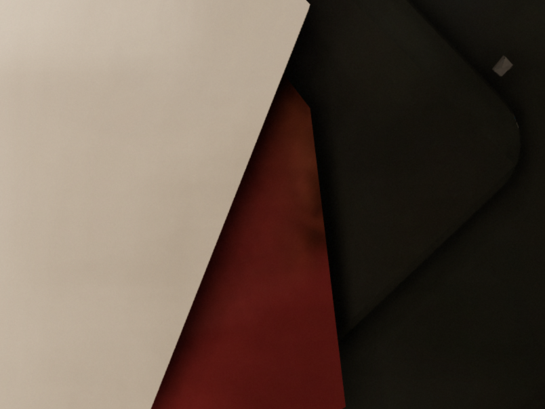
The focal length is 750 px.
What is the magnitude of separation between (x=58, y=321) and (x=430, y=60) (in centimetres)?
8.4

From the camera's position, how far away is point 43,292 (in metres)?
0.134

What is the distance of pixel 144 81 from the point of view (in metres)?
0.128

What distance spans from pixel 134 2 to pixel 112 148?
0.025 metres

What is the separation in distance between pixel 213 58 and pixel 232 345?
5.4 centimetres

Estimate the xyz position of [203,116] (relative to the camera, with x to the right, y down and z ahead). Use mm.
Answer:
(-12, -15, 128)

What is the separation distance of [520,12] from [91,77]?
0.281 ft

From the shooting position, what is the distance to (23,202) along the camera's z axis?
0.131 meters

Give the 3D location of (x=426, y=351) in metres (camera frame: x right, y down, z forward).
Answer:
(0.032, 0.031, 0.162)

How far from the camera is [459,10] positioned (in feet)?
0.494

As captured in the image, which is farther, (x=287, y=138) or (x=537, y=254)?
(x=537, y=254)

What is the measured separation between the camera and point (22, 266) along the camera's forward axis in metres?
0.133

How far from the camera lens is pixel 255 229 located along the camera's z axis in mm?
139

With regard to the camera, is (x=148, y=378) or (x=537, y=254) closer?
(x=148, y=378)

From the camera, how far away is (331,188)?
0.146m

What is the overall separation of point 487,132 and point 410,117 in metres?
0.015

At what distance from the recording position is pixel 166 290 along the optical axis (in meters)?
0.133

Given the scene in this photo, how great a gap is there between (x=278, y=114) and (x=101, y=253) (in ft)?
0.132

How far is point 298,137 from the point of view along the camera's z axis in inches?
5.37

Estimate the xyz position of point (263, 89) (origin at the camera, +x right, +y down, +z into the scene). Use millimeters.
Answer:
(-2, -20, 127)
